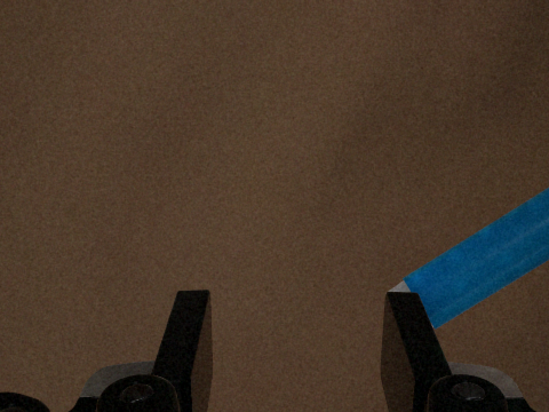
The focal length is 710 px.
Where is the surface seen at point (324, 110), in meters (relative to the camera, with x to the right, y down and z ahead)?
(0.024, -0.047, 0.345)

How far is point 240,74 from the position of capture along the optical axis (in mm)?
345

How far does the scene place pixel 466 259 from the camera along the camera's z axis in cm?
17.2

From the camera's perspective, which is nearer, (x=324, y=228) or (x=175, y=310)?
(x=175, y=310)

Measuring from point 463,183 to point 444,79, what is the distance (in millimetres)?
52

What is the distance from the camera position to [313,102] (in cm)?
34.5

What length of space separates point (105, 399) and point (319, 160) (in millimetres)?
247

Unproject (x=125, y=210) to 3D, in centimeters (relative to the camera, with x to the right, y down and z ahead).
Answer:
(-7.3, 0.2, 34.8)

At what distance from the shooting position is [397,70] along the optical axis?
1.130ft

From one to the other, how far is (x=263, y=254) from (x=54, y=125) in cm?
12.0

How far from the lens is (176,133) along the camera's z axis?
0.346m

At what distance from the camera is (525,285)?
1.146ft

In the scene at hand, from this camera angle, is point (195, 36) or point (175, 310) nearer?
point (175, 310)

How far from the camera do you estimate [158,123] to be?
0.346 meters

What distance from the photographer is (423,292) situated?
0.565 feet

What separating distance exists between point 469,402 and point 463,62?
0.263 meters

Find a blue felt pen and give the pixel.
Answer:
(524,244)
